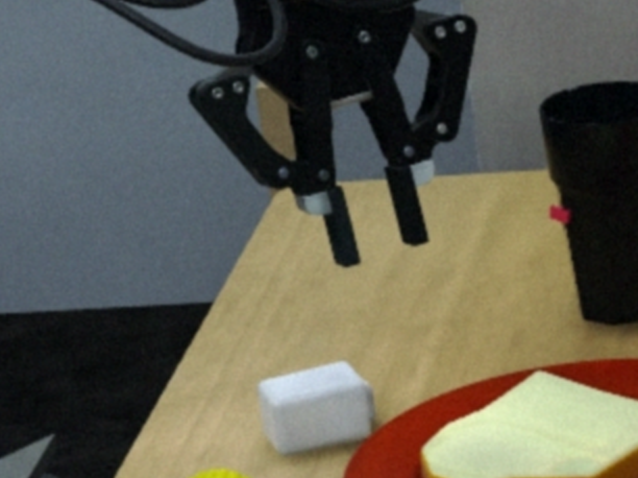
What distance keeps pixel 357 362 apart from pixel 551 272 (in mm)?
164

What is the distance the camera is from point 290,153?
2.795 metres

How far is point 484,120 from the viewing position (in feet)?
6.535

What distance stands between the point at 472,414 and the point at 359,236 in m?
0.399

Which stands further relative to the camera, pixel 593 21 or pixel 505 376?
pixel 593 21

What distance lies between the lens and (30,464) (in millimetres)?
1691

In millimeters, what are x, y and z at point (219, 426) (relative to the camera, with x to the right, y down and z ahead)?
(-55, 105, 1625)

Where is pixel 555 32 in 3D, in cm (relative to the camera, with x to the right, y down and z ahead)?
(16.0, -14.0, 196.1)

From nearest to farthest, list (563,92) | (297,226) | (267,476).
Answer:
(267,476) < (563,92) < (297,226)

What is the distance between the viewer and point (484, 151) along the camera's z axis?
6.562ft

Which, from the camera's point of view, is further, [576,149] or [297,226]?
[297,226]

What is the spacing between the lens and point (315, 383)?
61.99 inches

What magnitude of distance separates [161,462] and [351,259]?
0.293 metres

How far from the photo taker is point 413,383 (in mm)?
1649

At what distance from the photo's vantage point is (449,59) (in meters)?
1.340

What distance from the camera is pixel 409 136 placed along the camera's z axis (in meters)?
1.338

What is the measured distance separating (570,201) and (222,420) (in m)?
0.237
